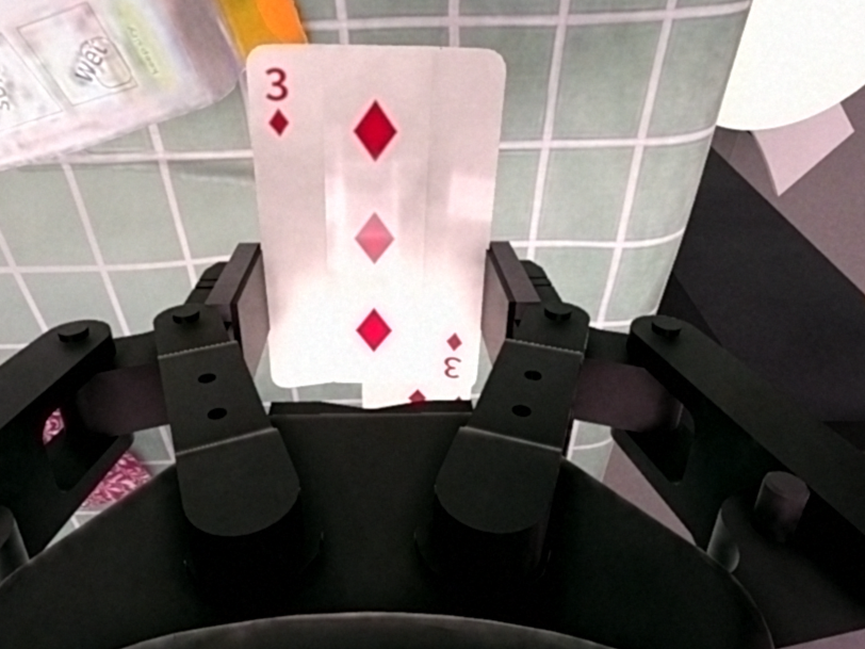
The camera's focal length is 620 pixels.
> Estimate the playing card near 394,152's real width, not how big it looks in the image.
5.5 centimeters
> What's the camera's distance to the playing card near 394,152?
14.2 centimeters
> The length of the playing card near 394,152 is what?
8.6 centimeters
